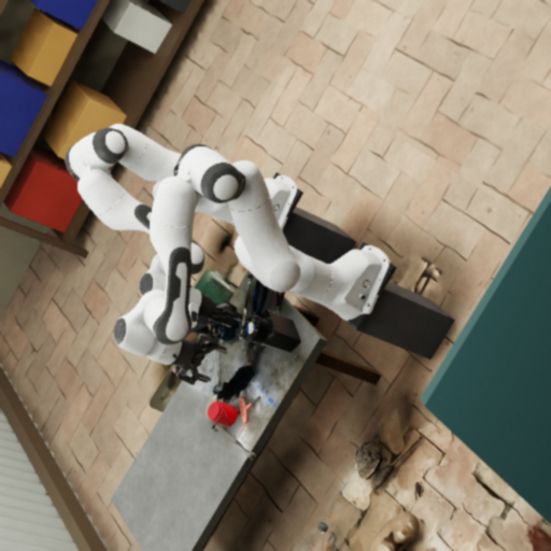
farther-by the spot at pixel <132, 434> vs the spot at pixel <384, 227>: 0.70 meters.
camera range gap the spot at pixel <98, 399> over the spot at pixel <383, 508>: 1.33 meters.
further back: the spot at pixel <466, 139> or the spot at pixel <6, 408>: The spot at pixel <6, 408>.
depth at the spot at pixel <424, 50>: 4.22 meters.
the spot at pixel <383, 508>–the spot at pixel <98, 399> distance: 1.69 meters.
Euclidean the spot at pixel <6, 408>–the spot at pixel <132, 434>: 0.75 meters.
